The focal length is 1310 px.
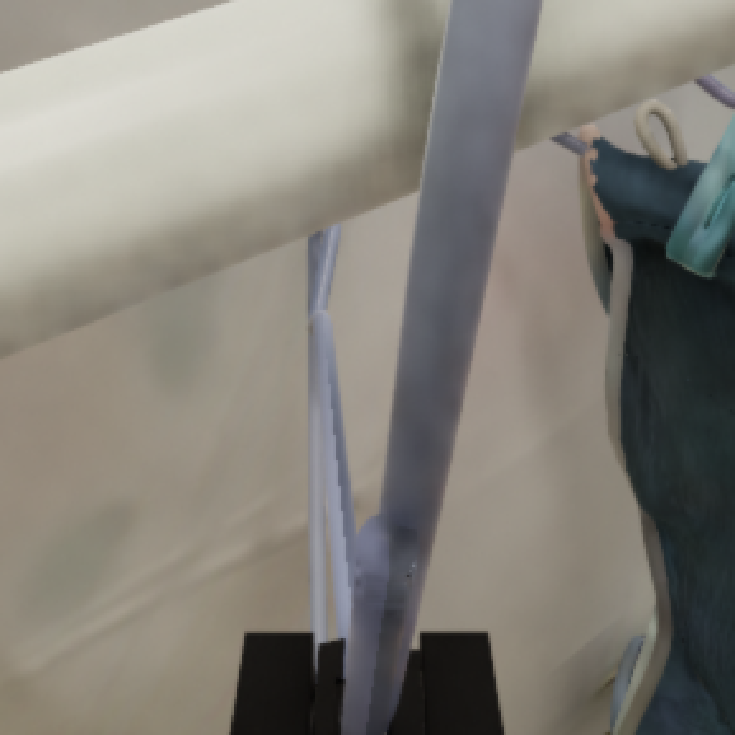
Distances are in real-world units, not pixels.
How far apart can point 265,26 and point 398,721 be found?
7.2 centimetres

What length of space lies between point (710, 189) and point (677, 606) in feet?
0.506

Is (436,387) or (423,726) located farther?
(423,726)

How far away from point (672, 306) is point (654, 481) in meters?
0.060

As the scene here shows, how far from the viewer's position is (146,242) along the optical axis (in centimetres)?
6.1

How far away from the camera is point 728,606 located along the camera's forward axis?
414 millimetres

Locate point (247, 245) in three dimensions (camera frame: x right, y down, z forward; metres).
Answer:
(-0.006, -0.006, 0.065)

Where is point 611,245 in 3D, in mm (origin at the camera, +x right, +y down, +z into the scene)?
(67, -34, 360)

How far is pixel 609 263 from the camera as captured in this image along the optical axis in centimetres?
37.4

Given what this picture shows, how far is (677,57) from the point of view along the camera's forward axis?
0.244ft

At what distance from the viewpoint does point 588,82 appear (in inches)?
2.80

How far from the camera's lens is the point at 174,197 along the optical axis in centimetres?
6.0

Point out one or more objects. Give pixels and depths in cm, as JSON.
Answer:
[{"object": "blue wire hanger", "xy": [456, 171], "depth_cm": 5.2}]

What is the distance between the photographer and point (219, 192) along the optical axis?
0.202ft

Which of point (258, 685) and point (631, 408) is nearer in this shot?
point (258, 685)

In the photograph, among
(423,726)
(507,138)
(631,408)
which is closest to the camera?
(507,138)

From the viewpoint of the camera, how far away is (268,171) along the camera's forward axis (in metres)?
0.062
